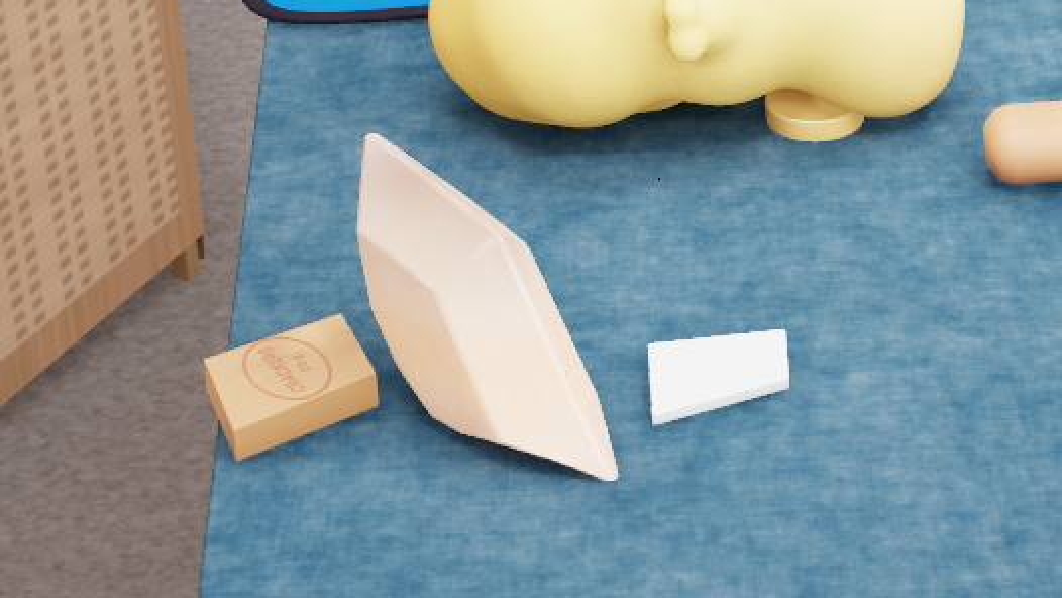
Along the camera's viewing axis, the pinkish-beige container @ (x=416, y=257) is 3.9 feet out.
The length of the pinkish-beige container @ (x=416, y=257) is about 0.4 feet.
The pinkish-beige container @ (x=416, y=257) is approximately 0.2 feet in width.
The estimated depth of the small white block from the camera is 4.0 feet.
